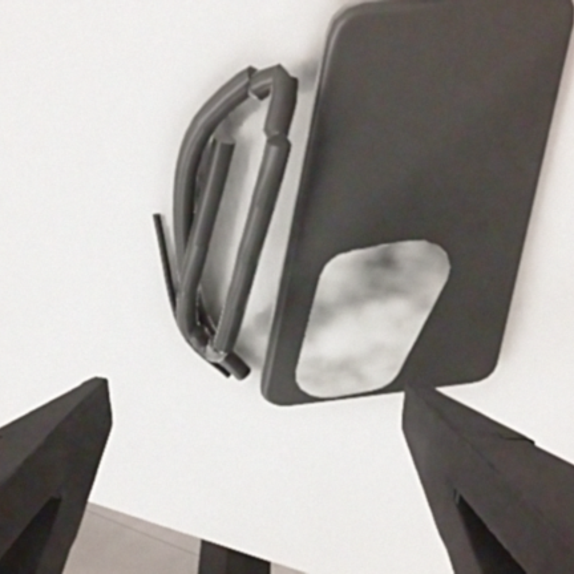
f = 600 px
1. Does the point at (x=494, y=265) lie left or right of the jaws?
Right
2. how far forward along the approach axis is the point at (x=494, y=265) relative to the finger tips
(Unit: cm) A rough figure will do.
Roughly 4 cm
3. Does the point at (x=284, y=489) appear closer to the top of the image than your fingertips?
No
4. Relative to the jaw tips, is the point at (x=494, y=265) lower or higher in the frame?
Higher
